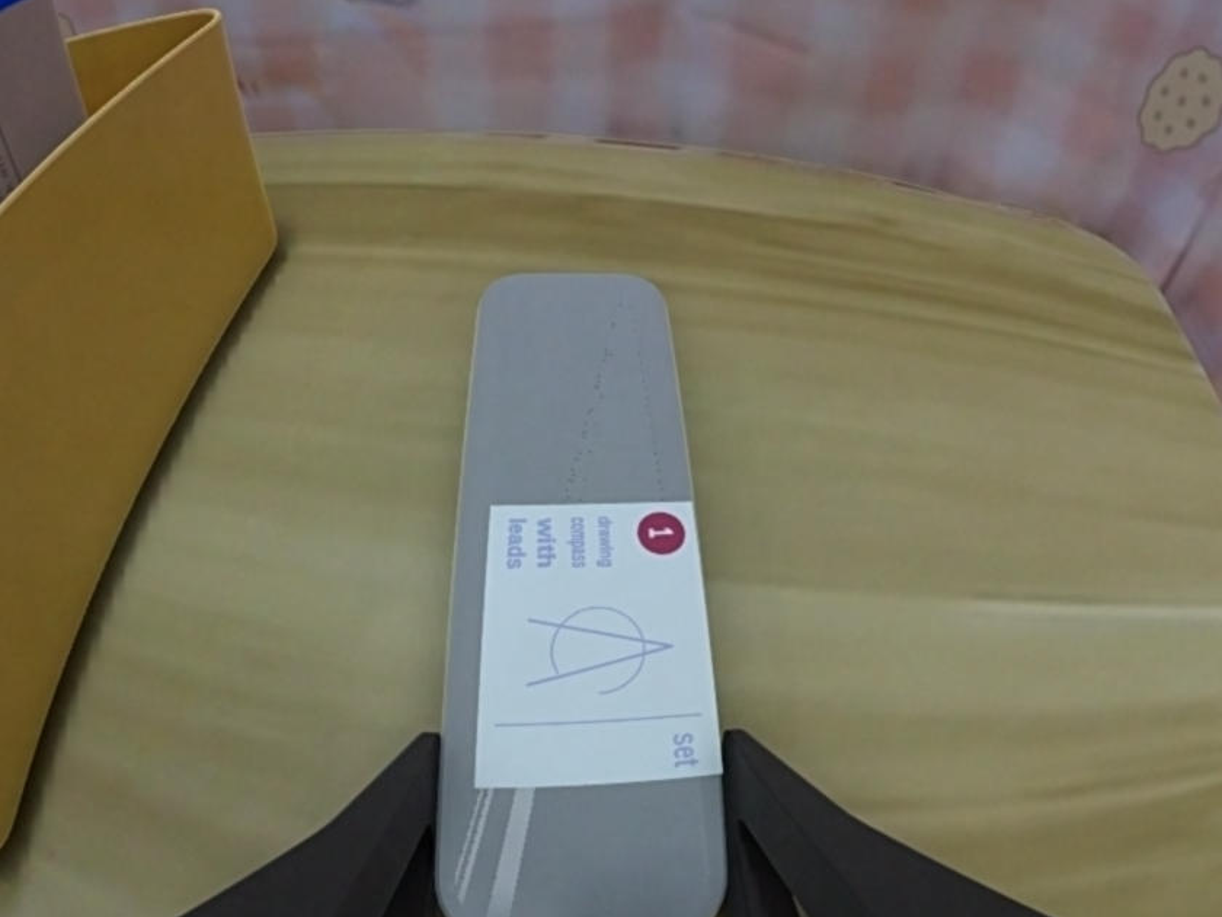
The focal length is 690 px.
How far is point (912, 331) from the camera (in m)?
0.188
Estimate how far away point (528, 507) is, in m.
0.121
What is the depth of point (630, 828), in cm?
8.9
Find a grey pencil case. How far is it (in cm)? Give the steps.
Location: (546, 597)
Opposite edges: (449, 611), (706, 611)
Span in the image = 706 - 449 = 257 px
Actual span ≈ 4.2 cm
Distance = focal length · actual span / span in the image = 690 · 4.2 / 257 = 11.3 cm
